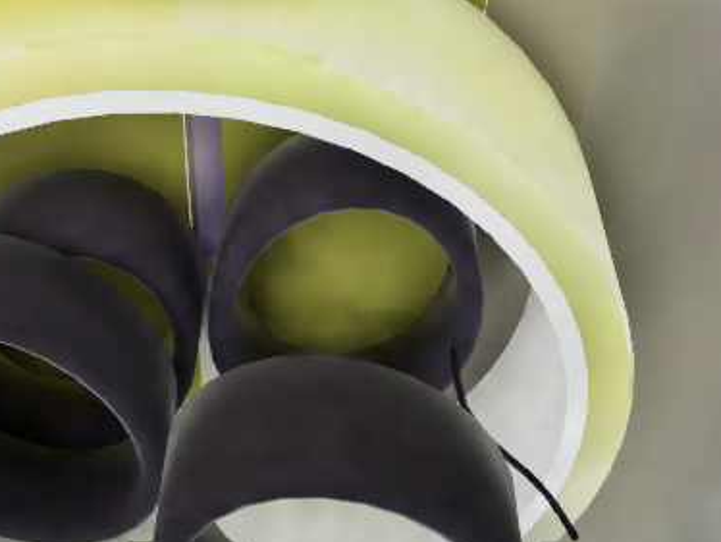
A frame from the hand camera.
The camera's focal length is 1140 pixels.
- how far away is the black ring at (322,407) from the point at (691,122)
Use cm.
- 5.8 cm
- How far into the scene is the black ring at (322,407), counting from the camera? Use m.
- 0.083 m
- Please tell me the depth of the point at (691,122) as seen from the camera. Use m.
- 0.120 m
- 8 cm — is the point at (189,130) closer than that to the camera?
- no
